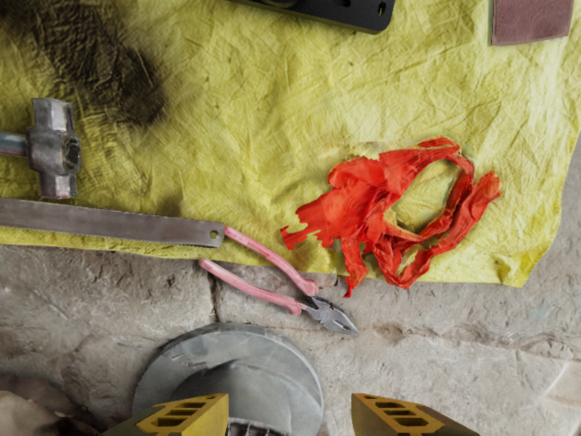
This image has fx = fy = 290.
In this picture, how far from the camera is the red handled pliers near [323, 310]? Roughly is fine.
Roughly 35 cm
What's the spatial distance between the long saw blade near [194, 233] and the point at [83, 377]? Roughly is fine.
Roughly 24 cm
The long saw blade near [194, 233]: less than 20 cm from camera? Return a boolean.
False
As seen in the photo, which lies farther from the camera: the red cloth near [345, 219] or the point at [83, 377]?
The point at [83, 377]
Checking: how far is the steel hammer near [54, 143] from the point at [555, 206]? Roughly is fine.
Roughly 50 cm
